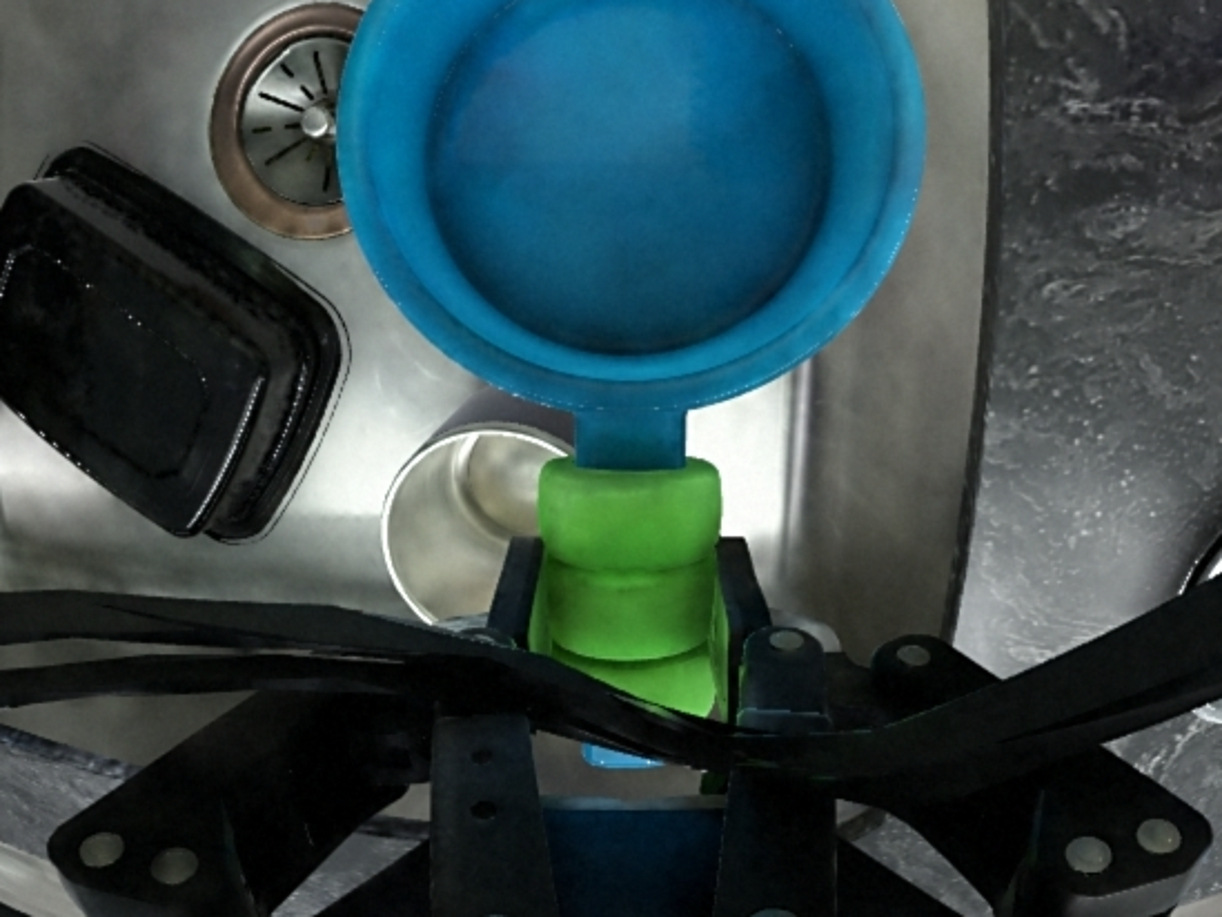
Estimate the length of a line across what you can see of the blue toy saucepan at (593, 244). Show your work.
True span ~ 10.4 cm
Endpoints: (336, 139), (830, 342)
Span in pixels = sqrt((830 - 336)**2 + (342 - 139)**2) = 534 px
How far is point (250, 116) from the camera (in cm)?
36.7
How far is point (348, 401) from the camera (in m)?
0.380
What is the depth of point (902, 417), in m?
0.288
